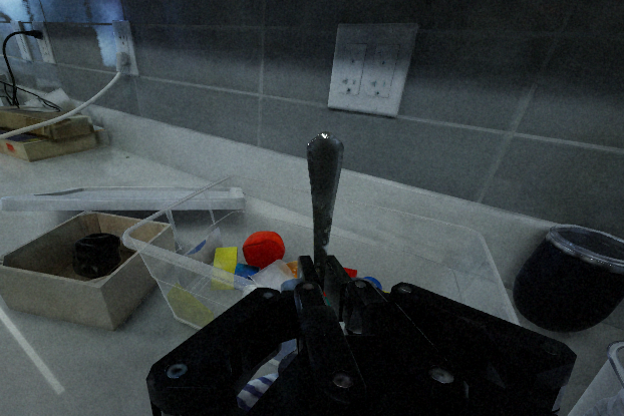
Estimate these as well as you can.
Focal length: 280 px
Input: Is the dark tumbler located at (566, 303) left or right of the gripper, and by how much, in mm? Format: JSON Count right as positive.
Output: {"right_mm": 302}
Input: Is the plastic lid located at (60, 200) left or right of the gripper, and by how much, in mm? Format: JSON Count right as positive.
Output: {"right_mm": -310}
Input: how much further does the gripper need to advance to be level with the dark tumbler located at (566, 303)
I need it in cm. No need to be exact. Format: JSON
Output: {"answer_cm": 9}
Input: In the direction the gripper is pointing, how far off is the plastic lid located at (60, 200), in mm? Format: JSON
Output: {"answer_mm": 251}
